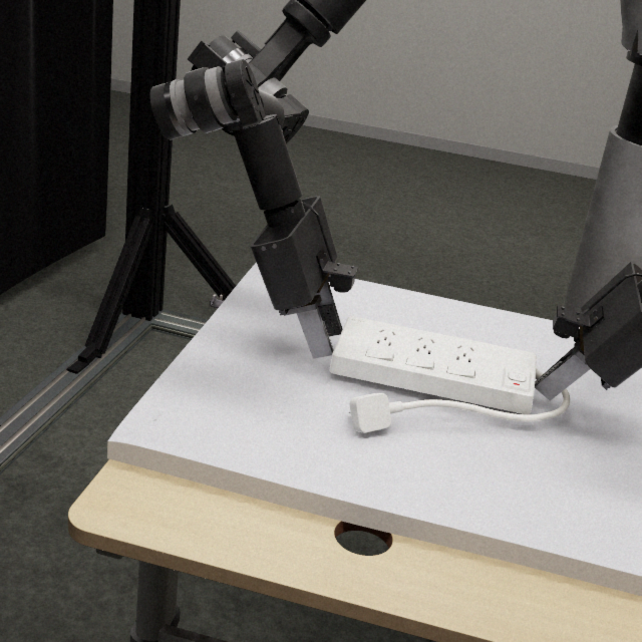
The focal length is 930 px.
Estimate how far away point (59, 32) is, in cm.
236.9
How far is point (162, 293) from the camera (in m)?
2.460
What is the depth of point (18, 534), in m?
1.667
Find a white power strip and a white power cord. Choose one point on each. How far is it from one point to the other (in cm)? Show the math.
White power strip: pixel (421, 354), depth ~ 101.2 cm
White power cord: pixel (366, 418), depth ~ 91.3 cm
Difference across the image ~ 8.8 cm
Depth difference = 101.2 - 91.3 = 9.9 cm
Total distance = sqrt(difference across the image**2 + depth difference**2) = sqrt(8.8**2 + 9.9**2) = 13.2 cm
